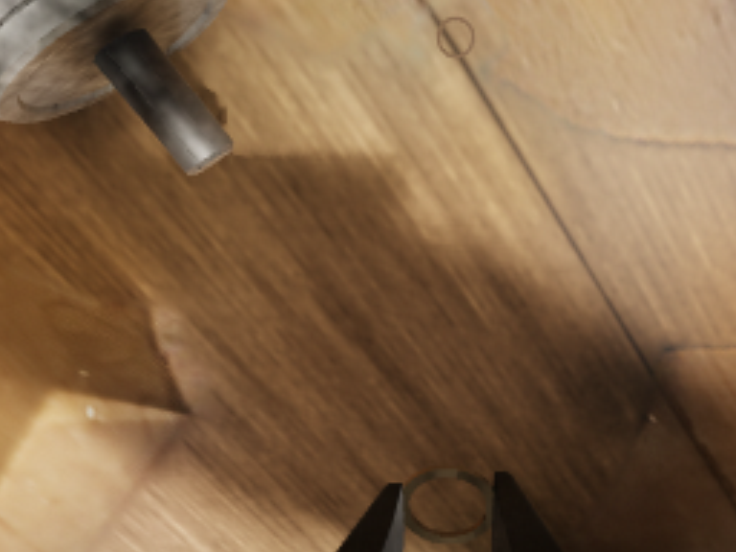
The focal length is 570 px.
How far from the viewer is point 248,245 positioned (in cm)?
16.7

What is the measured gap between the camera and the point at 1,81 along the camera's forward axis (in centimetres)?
10.7

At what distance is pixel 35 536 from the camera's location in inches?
8.97

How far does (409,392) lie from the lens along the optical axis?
176 millimetres

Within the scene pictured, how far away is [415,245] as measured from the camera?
157 mm

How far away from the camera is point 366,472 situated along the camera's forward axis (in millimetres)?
191

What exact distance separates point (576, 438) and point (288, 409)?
92 millimetres

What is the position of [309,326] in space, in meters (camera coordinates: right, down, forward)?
(-0.013, 0.016, 0.173)

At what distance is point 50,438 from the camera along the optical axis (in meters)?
0.208

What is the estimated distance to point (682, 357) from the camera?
154 millimetres

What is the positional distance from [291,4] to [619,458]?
0.161 metres

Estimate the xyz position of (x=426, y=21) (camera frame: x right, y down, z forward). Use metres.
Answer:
(0.017, -0.059, 0.135)

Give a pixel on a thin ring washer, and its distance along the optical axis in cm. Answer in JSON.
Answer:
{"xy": [415, 527], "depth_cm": 11.0}

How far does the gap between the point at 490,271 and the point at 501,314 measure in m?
0.014
